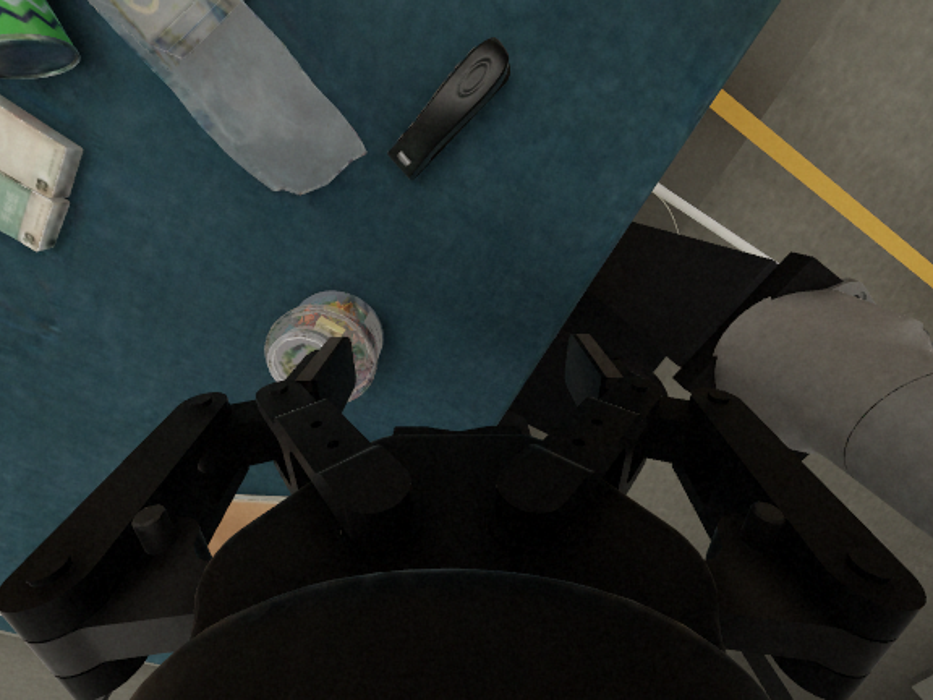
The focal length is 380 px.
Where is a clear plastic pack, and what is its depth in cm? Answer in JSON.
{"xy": [250, 73], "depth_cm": 29.3}
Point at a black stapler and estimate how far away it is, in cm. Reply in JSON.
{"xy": [410, 156], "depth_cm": 30.9}
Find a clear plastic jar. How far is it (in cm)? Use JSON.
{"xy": [378, 332], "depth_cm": 38.9}
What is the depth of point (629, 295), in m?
0.589
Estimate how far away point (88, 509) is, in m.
0.070
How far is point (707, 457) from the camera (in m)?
0.101
